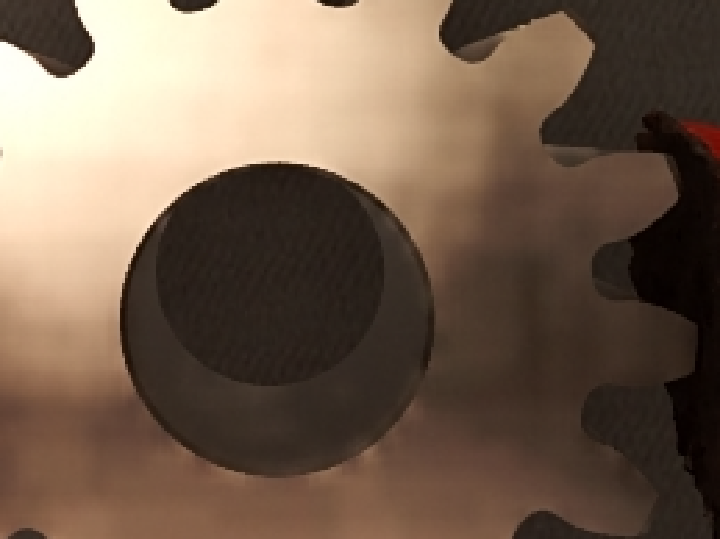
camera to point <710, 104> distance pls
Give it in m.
Roughly 0.170 metres from the viewpoint.
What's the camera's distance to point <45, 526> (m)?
0.078 metres.
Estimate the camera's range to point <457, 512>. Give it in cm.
Depth: 8.0 centimetres.
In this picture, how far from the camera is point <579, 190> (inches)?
Around 3.1 inches.
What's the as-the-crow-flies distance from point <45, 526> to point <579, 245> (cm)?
Approximately 3.0 centimetres.
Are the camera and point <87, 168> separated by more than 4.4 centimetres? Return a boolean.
true
